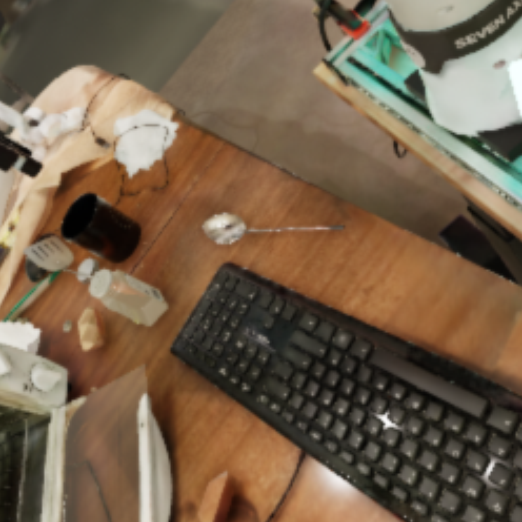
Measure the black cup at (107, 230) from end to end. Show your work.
Physical size ≈ 12.6 cm
Endpoints: (67, 210), (138, 246)
Size in pixels = √((138 - 67)² + (246 - 210)²) = 80 px
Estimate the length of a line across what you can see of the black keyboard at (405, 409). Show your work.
Physical size ≈ 14.3 cm
Endpoints: (354, 488), (441, 356)
Size in pixels = √((441 - 354)² + (488 - 356)²) = 158 px
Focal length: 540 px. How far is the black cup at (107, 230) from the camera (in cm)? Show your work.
Distance from the camera = focal length × physical size / size in pixels = 540 × 12.6 / 80 = 85.0 cm
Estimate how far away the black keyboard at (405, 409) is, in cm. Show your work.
Distance from the camera = focal length × physical size / size in pixels = 540 × 14.3 / 158 = 48.9 cm
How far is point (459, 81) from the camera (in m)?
0.51
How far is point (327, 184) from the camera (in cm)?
173.3
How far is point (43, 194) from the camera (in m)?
1.08
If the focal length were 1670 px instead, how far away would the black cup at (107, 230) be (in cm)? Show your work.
Distance from the camera = focal length × physical size / size in pixels = 1670 × 12.6 / 80 = 263.0 cm
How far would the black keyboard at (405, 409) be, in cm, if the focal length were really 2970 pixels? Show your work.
Distance from the camera = focal length × physical size / size in pixels = 2970 × 14.3 / 158 = 268.8 cm
